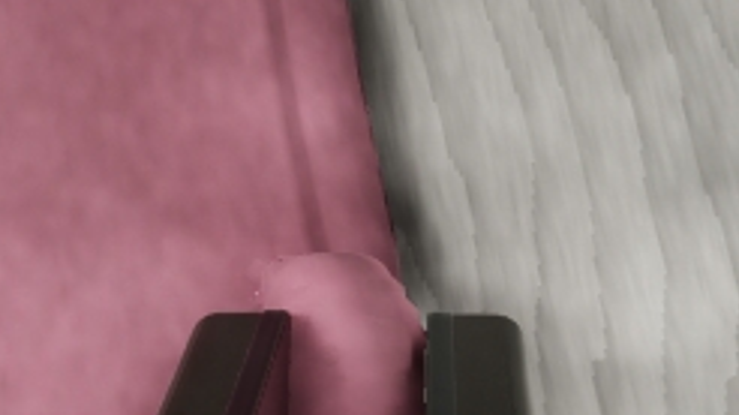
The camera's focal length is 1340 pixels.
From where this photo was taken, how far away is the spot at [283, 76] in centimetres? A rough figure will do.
12 cm
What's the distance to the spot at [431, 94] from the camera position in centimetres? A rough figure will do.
12 cm
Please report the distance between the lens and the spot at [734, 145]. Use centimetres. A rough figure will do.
12 cm
